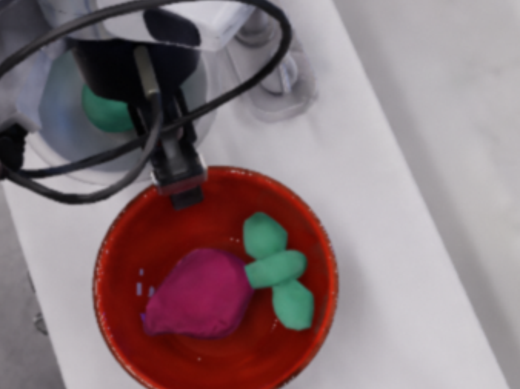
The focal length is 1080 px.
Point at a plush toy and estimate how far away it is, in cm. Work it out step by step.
Pixel: (203, 295)
Opposite edges: (158, 285), (307, 268)
Size in the image = sqrt((307 - 158)^2 + (285 - 268)^2) = 150 px
Actual size ≈ 9.9 cm
Depth = focal length * actual size / size in the image = 1080 * 9.9 / 150 = 71.3 cm
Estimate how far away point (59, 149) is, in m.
0.877
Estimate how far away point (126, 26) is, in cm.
55.9
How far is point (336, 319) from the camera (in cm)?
80.2
